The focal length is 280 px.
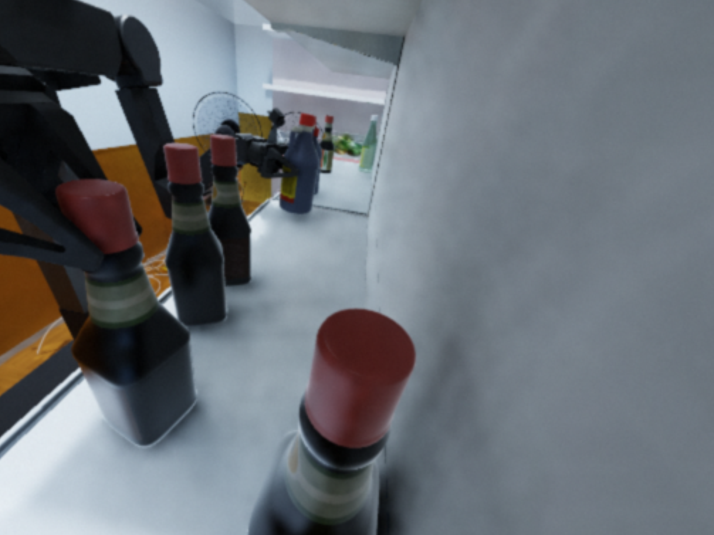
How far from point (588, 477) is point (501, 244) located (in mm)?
54

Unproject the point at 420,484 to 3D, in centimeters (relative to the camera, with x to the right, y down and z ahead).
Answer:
(2.3, 8.3, 10.6)

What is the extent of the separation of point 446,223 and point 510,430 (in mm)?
89

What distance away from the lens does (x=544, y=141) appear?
75mm

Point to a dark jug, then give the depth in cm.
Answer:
[300,155], 62.6 cm

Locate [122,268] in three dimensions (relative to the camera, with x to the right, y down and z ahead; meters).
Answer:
(-0.139, 0.001, 0.146)

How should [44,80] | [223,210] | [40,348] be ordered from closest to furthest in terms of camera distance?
[223,210]
[44,80]
[40,348]

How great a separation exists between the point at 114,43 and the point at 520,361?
2.937 feet

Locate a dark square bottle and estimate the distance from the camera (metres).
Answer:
(134, 355), 0.165 metres

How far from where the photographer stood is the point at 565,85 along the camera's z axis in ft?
0.235

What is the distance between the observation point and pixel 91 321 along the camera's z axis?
159 mm

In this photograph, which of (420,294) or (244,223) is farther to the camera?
(244,223)

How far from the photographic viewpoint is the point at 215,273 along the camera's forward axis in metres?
0.304

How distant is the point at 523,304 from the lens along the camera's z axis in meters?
0.070

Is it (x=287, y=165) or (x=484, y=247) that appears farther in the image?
(x=287, y=165)

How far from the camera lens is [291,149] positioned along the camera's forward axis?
0.618 metres

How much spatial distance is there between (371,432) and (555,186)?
79 mm

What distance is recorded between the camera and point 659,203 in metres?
0.046

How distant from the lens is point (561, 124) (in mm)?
70
